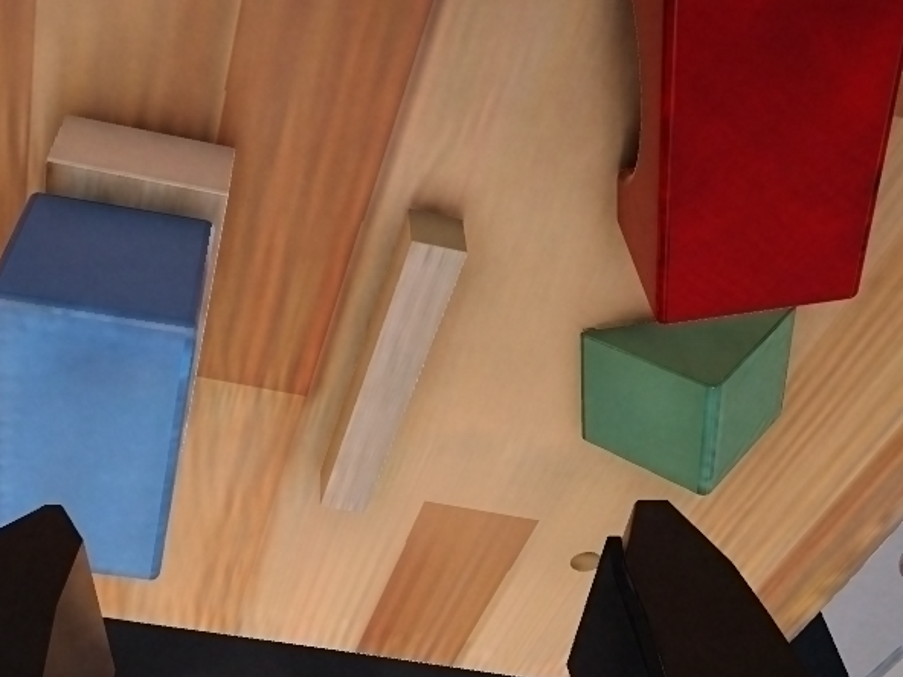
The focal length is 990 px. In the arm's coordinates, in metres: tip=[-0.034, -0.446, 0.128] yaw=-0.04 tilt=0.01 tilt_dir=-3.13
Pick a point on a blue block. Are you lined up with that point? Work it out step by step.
Blue block: pixel (102, 275)
Going straight down, the gripper lands at: (340, 170)
Gap right in the picture ≈ -0.034 m
Gap up in the picture ≈ 0.005 m (as if seen from straight overhead; perspective puts the point's pixel below the landing spot)
Picture right, in the arm's axes = (cos(yaw), sin(yaw)) = (cos(-0.04), sin(-0.04)) = (0.999, -0.040)
Picture up, in the arm's axes = (-sin(yaw), cos(yaw)) = (0.040, 0.999)
Move = gap right · picture right + gap up · picture up = -0.034 · (0.999, -0.040) + 0.005 · (0.040, 0.999) = (-0.034, 0.006) m
New position = tip + move = (-0.034, -0.446) + (-0.034, 0.006) = (-0.068, -0.440) m
Length of the move = √((-0.034)² + 0.006²) = 0.035 m
Lined up (within 0.02 m)? 0.035 ≥ 0.02, so no
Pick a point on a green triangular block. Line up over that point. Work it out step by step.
Green triangular block: pixel (638, 381)
Going straight down, the gripper lands at: (340, 170)
Gap right in the picture ≈ 0.057 m
Gap up in the picture ≈ -0.039 m
Picture right, in the arm's axes = (cos(yaw), sin(yaw)) = (cos(-0.04), sin(-0.04)) = (0.999, -0.040)
Picture up, in the arm's axes = (-sin(yaw), cos(yaw)) = (0.040, 0.999)
Move = gap right · picture right + gap up · picture up = 0.057 · (0.999, -0.040) + (-0.039) · (0.040, 0.999) = (0.055, -0.041) m
New position = tip + move = (-0.034, -0.446) + (0.055, -0.041) = (0.021, -0.487) m
Length of the move = √(0.055² + (-0.041)²) = 0.069 m
Lined up already (within 0.02 m)? 0.069 ≥ 0.02, so no
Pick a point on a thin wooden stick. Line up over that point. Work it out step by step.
Thin wooden stick: pixel (388, 375)
Going straight down, the gripper lands at: (340, 170)
Gap right in the picture ≈ 0.010 m
Gap up in the picture ≈ -0.038 m
Picture right, in the arm's axes = (cos(yaw), sin(yaw)) = (cos(-0.04), sin(-0.04)) = (0.999, -0.040)
Picture up, in the arm's axes = (-sin(yaw), cos(yaw)) = (0.040, 0.999)
Move = gap right · picture right + gap up · picture up = 0.010 · (0.999, -0.040) + (-0.038) · (0.040, 0.999) = (0.008, -0.038) m
New position = tip + move = (-0.034, -0.446) + (0.008, -0.038) = (-0.026, -0.484) m
Length of the move = √(0.008² + (-0.038)²) = 0.039 m
Lined up already (within 0.02 m)? 0.039 ≥ 0.02, so no
